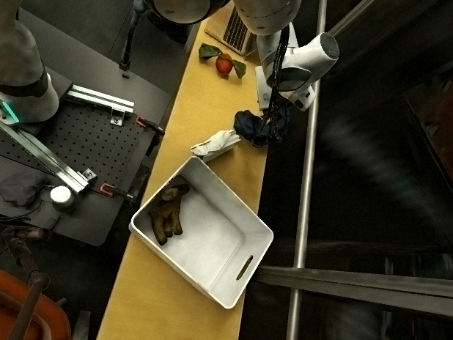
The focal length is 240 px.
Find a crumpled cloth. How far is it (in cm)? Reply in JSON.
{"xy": [210, 150], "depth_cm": 88.9}
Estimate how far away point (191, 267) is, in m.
0.824
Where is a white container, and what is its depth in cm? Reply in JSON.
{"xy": [210, 270], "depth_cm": 85.1}
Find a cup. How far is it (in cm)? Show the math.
Location: (67, 200)
Edge pixels: (52, 204), (73, 193)
Apparent size = sqrt((73 - 52)**2 + (204 - 193)**2) = 24 px
Actual size ~ 6.3 cm
Distance from the camera = focal length * actual size / apparent size = 240 * 6.3 / 24 = 63.0 cm
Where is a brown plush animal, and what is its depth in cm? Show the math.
Location: (175, 195)
Edge pixels: (161, 245), (170, 187)
Apparent size = sqrt((170 - 161)**2 + (245 - 187)**2) = 59 px
Actual size ~ 18.9 cm
Distance from the camera = focal length * actual size / apparent size = 240 * 18.9 / 59 = 76.9 cm
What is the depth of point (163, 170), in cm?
86.4
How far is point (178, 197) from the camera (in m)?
0.809
